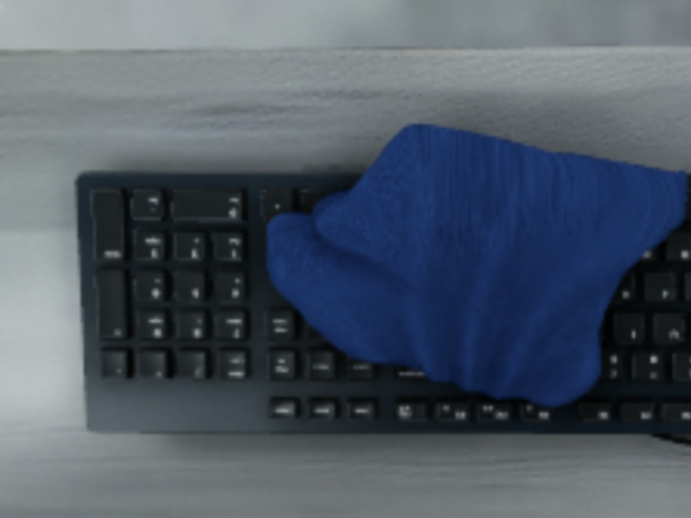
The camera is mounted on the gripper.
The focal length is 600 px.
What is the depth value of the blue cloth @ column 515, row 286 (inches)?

10.5 inches

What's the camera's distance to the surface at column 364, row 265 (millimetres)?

288 millimetres

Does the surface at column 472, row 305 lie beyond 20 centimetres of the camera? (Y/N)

Y

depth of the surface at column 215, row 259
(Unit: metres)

0.317 metres

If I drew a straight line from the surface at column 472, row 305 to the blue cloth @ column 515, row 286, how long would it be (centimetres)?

2.2 centimetres

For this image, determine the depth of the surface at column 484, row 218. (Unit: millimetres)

262 millimetres

